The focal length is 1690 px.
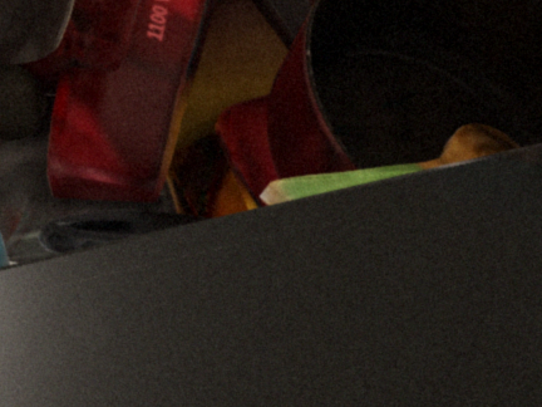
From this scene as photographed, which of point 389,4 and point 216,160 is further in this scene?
point 216,160

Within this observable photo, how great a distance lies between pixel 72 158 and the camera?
33.99 inches

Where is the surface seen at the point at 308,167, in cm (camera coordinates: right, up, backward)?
(1.9, 1.8, -84.4)

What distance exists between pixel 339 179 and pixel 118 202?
16.2cm

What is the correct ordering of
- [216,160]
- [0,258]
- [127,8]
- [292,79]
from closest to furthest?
[0,258]
[292,79]
[127,8]
[216,160]

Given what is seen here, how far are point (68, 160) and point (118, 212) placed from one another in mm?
52

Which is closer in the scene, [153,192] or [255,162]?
[153,192]

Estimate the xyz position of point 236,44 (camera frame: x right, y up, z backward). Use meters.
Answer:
(-0.021, 0.095, -1.010)

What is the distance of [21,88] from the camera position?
88.6 cm

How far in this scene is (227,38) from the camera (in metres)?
1.005

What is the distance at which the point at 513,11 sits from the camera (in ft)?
3.099

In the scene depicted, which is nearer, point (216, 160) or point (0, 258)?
point (0, 258)

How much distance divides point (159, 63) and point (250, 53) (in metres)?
0.124

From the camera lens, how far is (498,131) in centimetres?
96.0

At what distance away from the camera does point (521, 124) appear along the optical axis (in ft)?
3.186

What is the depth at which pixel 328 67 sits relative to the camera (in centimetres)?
93.9

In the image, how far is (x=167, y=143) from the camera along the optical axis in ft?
2.883

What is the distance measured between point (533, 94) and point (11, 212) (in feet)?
1.001

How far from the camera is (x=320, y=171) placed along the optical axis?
836 millimetres

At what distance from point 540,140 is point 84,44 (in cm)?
26.7

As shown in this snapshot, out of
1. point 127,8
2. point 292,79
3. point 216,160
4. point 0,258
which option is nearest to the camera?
point 0,258

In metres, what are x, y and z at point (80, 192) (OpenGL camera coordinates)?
(-0.098, 0.006, -0.872)

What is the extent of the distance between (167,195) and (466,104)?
0.636 feet
